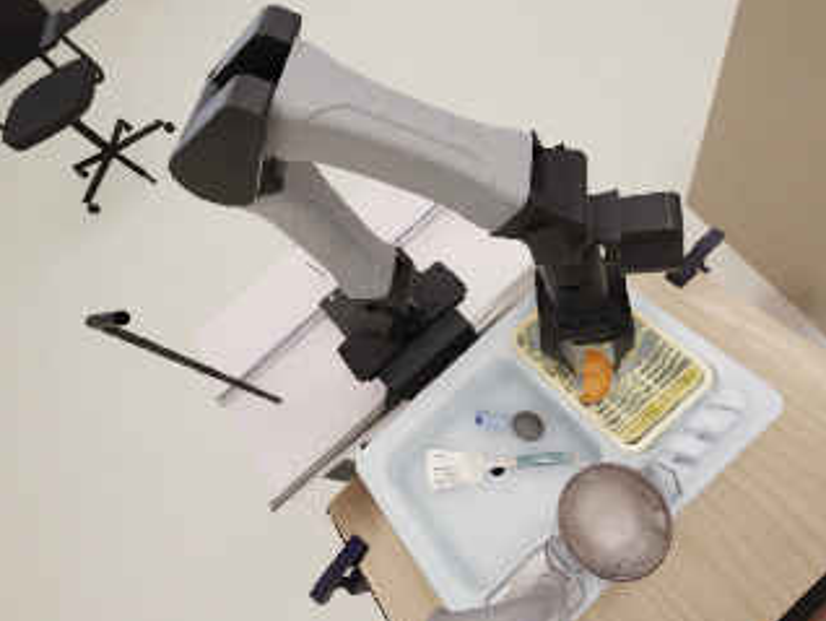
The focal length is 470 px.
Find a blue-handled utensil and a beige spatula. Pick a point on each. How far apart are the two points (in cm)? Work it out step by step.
Blue-handled utensil: pixel (533, 422), depth ≈ 58.4 cm
Beige spatula: pixel (471, 461), depth ≈ 58.9 cm
Difference in the image plane ≈ 9.1 cm
Depth difference = 58.9 − 58.4 = 0.5 cm
Straight-line distance = √(difference in the image plane² + depth difference²) = √(9.1² + 0.5²) = 9.1 cm
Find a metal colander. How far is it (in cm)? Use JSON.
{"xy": [609, 500], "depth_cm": 46.8}
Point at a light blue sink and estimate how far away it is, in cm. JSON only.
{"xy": [450, 528], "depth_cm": 56.5}
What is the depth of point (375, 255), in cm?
50.1
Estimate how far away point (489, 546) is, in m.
0.544
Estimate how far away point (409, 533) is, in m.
0.520
